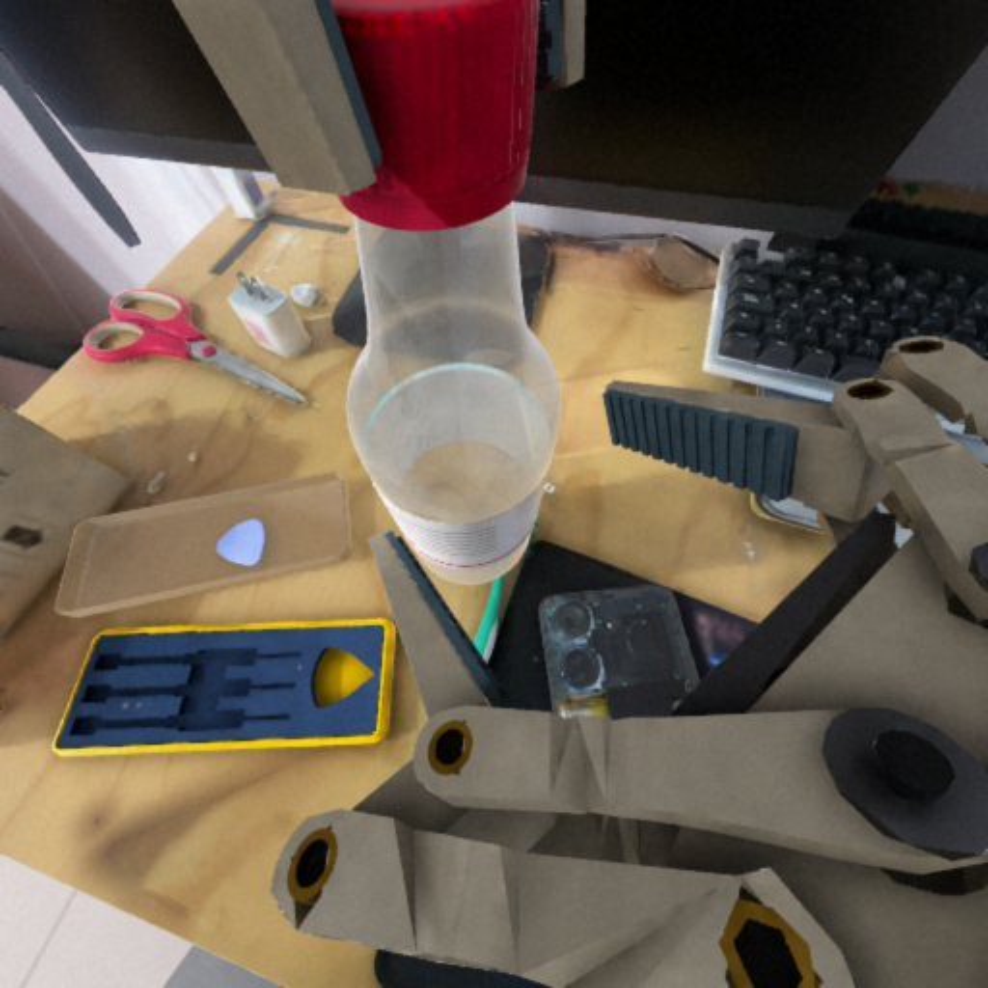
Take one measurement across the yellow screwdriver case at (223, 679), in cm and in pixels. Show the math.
Physical size ≈ 6.2 cm
Edge pixels: (221, 625), (226, 748)
Size in the image = √((226 − 221)² + (748 − 625)²) = 123 px
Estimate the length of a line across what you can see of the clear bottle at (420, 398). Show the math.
Physical size ≈ 5.8 cm
Edge pixels: (345, 405), (559, 387)
Size in the image = √((559 − 345)² + (405 − 387)²) = 215 px
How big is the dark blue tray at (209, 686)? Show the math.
Physical size ≈ 16.0 cm
Edge pixels: (77, 691), (380, 678)
Size in the image = √((380 − 77)² + (691 − 678)²) = 303 px
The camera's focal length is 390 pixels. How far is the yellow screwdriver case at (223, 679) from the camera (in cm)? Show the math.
Distance = focal length × physical size ÷ size in the image = 390 × 6.2 ÷ 123 = 19.7 cm
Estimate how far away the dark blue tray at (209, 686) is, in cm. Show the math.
Distance = focal length × physical size ÷ size in the image = 390 × 16.0 ÷ 303 = 20.6 cm
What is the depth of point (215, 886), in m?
0.181
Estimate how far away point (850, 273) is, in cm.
29.4
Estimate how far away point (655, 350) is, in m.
0.326
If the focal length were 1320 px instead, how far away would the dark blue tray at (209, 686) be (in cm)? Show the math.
Distance = focal length × physical size ÷ size in the image = 1320 × 16.0 ÷ 303 = 69.7 cm
